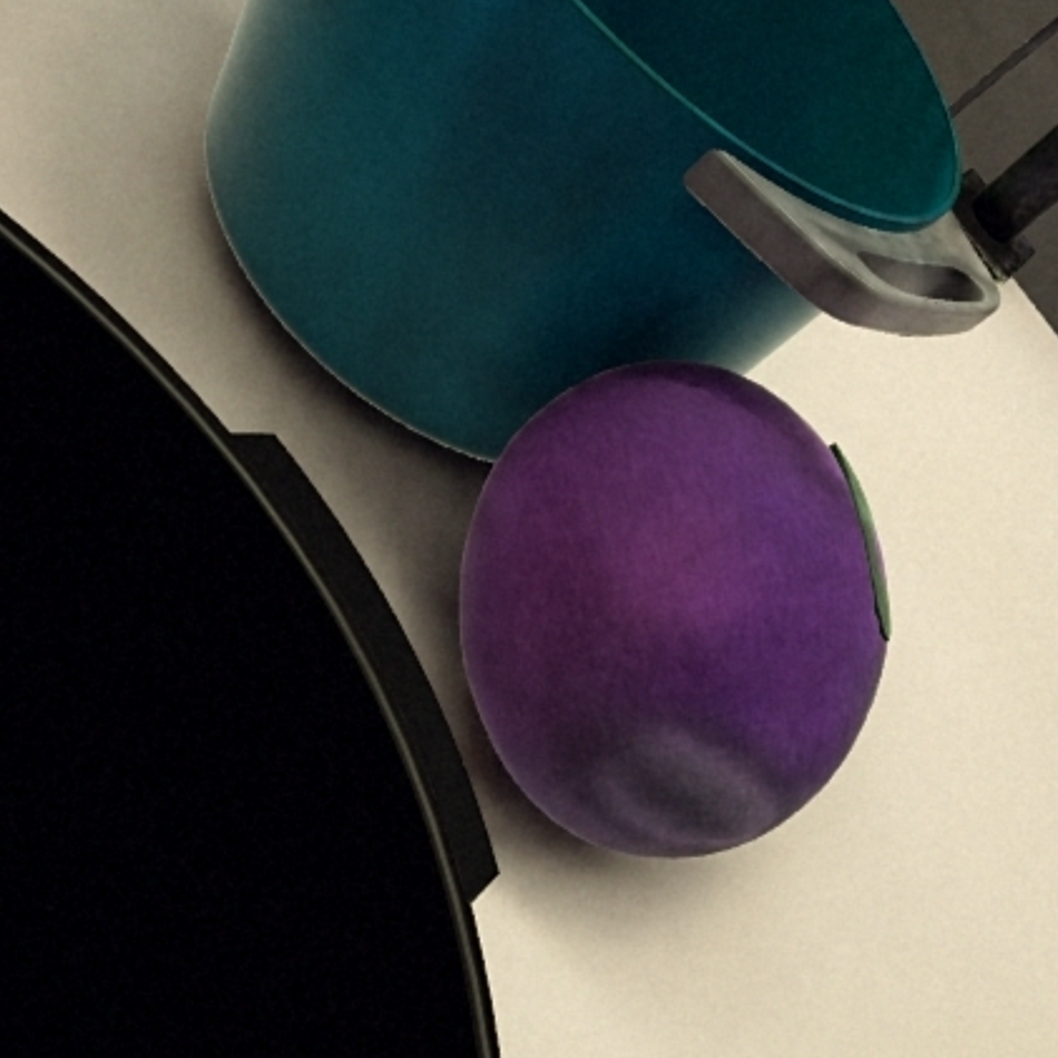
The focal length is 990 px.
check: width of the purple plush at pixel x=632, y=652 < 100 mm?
yep
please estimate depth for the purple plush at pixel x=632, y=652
128 mm
